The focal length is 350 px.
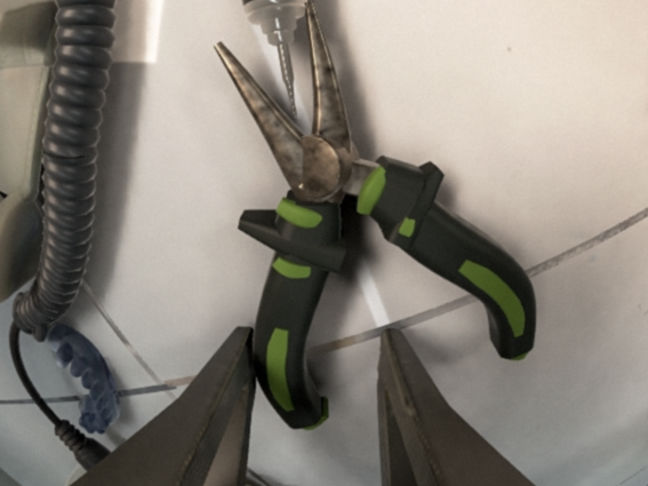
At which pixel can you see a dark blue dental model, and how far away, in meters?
(109,411), 0.113 meters

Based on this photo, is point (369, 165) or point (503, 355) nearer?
point (369, 165)

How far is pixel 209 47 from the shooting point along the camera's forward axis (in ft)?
0.222

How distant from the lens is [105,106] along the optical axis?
0.073m

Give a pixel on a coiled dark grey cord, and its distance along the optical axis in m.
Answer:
[64,247], 0.075 m

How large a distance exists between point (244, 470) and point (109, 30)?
0.116 meters

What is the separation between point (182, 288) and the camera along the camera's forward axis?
0.095m

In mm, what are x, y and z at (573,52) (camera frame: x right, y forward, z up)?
(66, 65, 49)

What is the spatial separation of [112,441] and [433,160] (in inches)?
7.66

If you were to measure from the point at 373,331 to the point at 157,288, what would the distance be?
0.065 meters

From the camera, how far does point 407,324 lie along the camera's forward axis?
0.101 m

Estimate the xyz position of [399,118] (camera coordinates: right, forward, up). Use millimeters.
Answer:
(17, 75, 28)

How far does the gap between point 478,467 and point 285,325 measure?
51 millimetres

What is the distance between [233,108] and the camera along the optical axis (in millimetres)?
74

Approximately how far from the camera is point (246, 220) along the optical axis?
0.073m

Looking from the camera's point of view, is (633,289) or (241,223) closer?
(241,223)

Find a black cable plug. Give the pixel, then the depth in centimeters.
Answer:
(93, 454), 11.4 centimeters

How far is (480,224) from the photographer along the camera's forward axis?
87mm

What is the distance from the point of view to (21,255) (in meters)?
0.074
